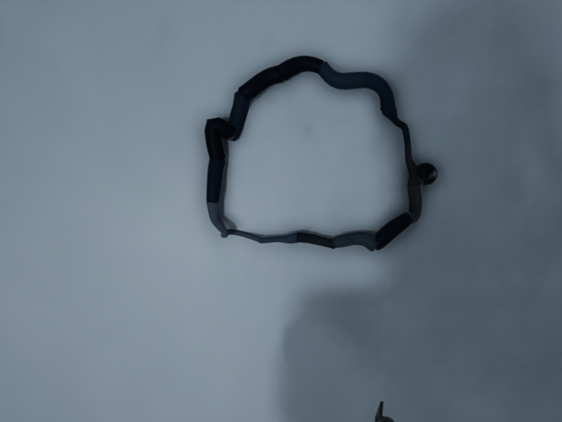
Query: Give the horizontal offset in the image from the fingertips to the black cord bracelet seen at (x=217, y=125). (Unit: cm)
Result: left: 2.8 cm
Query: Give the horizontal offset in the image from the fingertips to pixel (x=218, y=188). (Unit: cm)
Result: left: 2.8 cm
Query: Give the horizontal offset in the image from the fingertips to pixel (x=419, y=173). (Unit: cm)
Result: right: 4.3 cm
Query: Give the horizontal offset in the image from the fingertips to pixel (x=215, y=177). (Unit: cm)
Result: left: 2.9 cm
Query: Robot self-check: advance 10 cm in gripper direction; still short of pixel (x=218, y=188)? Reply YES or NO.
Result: NO
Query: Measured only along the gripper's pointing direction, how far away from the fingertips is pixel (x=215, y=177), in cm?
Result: 6.0 cm
